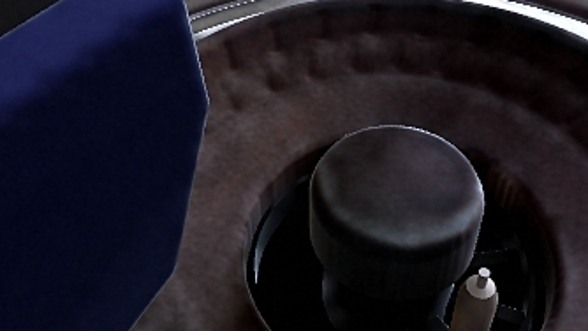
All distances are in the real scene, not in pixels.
- spatial distance point (x=544, y=168) to point (x=532, y=189): 0.005 m
- distance camera to point (x=242, y=215): 0.159 m
- closest between point (x=532, y=189) and point (x=138, y=122): Point (x=138, y=122)
- nearest to cam (point (x=544, y=168)|point (x=324, y=203)): Point (x=324, y=203)
- point (x=474, y=48) distance from lens: 0.178 m
- point (x=249, y=249) range from camera: 0.164 m
- point (x=242, y=215) distance from point (x=249, y=249): 0.009 m
